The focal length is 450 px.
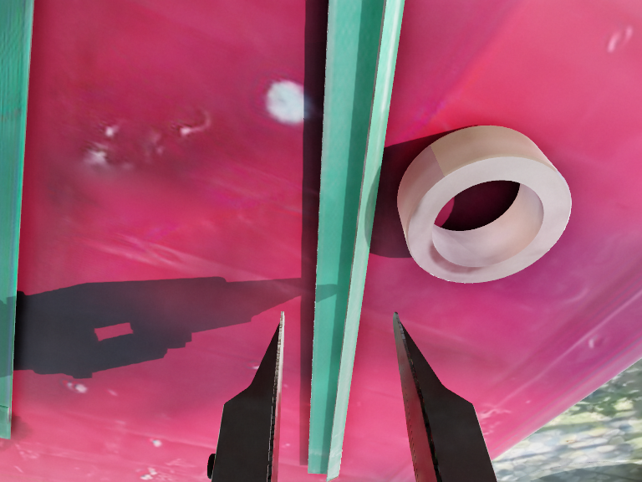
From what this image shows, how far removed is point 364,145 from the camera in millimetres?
117

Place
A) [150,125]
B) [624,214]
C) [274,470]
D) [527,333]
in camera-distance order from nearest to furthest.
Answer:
1. [274,470]
2. [150,125]
3. [624,214]
4. [527,333]

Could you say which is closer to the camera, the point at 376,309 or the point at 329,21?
the point at 329,21

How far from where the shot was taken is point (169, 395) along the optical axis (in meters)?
0.196

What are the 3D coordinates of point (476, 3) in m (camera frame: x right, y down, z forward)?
(0.035, -0.053, 0.100)

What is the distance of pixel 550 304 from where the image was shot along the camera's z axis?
0.162 meters

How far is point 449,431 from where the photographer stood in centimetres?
9.5

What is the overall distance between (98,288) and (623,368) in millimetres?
209

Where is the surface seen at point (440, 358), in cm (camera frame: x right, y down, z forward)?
(4.8, 4.8, 18.2)

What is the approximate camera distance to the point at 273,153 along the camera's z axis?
123 mm

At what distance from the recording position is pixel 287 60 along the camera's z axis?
0.352 ft

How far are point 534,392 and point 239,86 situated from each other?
17.8cm

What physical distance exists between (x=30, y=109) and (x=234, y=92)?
5.3cm

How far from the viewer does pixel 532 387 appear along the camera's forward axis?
0.641 feet

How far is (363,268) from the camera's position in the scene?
0.143 meters

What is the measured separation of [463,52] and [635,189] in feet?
0.229

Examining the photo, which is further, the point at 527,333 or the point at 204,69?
the point at 527,333
